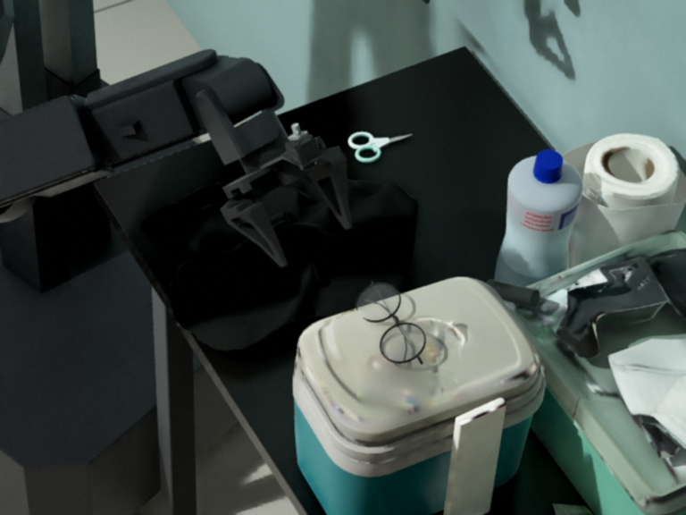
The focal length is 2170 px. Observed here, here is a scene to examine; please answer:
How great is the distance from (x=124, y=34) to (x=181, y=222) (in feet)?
4.274

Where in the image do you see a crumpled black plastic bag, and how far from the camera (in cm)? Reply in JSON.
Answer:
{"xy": [639, 302], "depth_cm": 236.0}

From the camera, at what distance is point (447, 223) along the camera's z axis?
2.675 meters

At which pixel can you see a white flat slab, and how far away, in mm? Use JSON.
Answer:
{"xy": [483, 445], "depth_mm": 2285}

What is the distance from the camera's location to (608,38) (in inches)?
100.67

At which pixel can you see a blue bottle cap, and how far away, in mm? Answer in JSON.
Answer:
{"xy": [547, 158], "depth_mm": 2411}

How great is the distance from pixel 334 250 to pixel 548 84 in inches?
14.50

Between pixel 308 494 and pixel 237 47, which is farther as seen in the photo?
pixel 237 47

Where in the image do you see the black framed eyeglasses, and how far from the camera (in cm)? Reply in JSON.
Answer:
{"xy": [379, 298], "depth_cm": 230.6}

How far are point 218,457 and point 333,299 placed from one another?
31.51 inches

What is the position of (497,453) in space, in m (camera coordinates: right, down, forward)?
(0.164, 0.209, 2.313)

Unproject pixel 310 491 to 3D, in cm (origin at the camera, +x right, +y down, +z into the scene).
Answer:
(-3.6, 25.9, 240.7)

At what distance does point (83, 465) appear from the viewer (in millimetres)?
2966

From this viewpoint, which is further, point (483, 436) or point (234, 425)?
point (234, 425)

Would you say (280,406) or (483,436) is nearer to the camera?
(483,436)

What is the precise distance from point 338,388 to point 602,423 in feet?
0.968

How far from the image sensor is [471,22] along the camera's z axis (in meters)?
2.865

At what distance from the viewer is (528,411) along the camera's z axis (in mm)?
2304

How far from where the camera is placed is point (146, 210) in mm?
2670

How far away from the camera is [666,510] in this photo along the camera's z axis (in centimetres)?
224.8

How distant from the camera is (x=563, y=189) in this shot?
2420mm
